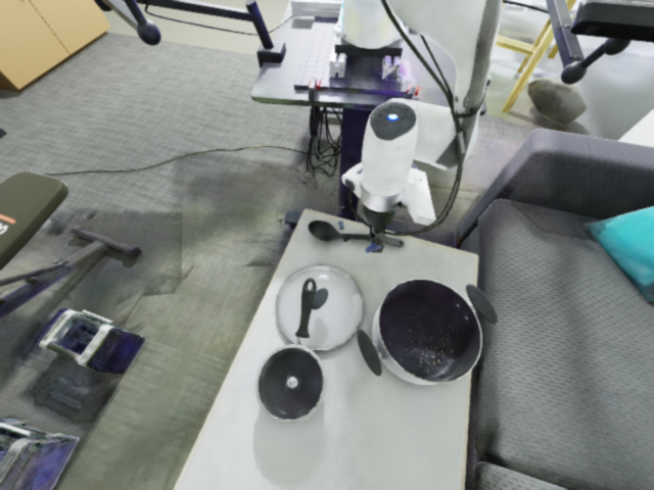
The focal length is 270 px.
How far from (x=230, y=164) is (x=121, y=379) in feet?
3.841

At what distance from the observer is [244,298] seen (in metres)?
1.192

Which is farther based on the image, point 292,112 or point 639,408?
point 292,112

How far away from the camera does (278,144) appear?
5.547 ft

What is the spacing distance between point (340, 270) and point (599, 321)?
2.250ft

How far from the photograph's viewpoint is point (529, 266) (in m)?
0.784

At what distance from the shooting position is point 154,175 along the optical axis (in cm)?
156.3

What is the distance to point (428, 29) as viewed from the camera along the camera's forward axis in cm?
31.8

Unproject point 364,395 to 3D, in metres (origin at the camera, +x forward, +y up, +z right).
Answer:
(0.620, -0.349, 0.086)

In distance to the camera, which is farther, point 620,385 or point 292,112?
point 292,112

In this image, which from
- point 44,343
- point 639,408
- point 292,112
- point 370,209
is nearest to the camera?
point 370,209

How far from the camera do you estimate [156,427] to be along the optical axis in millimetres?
957

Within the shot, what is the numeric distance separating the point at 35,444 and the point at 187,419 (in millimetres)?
414

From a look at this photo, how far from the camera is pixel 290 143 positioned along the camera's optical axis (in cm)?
169.5

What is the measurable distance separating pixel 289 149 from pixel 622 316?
5.221ft

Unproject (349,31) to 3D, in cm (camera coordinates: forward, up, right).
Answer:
(66.1, 52.9, 5.7)

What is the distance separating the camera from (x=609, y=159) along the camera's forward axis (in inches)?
29.88
